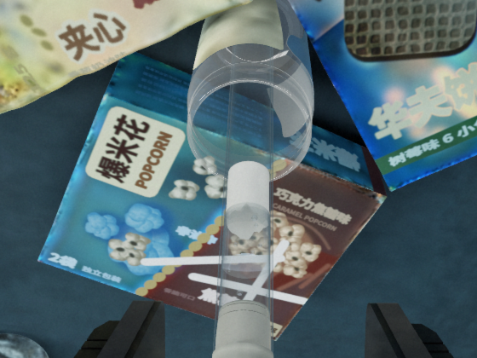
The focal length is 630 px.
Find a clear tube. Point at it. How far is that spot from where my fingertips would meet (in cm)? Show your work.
Where the fingertips would meet: pixel (265, 347), depth ≈ 14.8 cm
Clear tube: pixel (249, 226), depth ≈ 23.5 cm
Forward = object depth − fingertip depth = 23.5 − 14.8 = 8.7 cm
Right of the fingertips ≈ -0.7 cm
Down from the fingertips ≈ -1.9 cm
Distance = √(forward² + right² + down²) = √(8.7² + (-0.7)² + (-1.9)²) = 8.9 cm
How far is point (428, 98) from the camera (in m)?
0.325
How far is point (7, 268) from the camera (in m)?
0.457
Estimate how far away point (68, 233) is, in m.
0.372
